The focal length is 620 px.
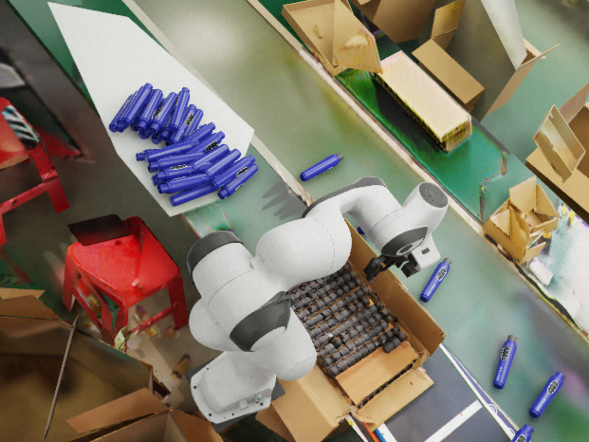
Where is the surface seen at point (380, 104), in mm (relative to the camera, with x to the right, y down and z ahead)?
(326, -438, 2315)

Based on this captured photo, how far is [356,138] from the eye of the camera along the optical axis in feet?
7.24

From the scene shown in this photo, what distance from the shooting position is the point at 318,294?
174.8 cm

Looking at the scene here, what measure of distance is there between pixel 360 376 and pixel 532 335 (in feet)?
2.05

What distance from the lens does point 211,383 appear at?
1523 millimetres

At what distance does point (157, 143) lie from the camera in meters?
1.97

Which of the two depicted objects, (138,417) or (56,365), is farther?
(56,365)

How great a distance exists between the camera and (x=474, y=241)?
6.791 feet

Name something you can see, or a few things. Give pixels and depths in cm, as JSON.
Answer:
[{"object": "red stool", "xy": [109, 267], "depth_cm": 205.6}, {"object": "long cardboard slab", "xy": [441, 109], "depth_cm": 233.4}, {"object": "brown cardboard box", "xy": [518, 210], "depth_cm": 217.2}]

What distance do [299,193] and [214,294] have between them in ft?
3.37

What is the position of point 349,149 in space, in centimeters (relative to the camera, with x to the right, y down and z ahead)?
(19.5, -25.3, 217.2)

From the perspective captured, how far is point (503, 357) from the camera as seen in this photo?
181.1 centimetres

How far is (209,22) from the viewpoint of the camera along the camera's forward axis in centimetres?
236.6

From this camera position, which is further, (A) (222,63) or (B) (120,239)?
(A) (222,63)

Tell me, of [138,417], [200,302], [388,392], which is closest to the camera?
[200,302]

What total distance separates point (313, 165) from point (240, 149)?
24.7 cm

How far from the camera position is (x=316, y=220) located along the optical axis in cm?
107.4

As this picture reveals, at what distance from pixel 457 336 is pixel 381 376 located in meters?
0.32
